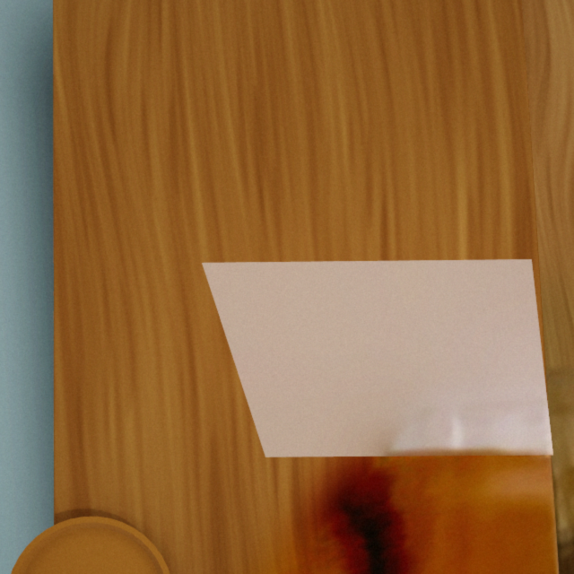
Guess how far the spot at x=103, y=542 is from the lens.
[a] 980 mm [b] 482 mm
[a]
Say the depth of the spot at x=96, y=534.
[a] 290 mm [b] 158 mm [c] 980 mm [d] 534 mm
[c]
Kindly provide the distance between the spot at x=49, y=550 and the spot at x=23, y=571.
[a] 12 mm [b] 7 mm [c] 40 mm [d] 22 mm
[d]
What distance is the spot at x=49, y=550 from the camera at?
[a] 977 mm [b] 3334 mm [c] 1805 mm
[a]
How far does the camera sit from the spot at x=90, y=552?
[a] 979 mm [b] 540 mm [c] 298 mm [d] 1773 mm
[a]
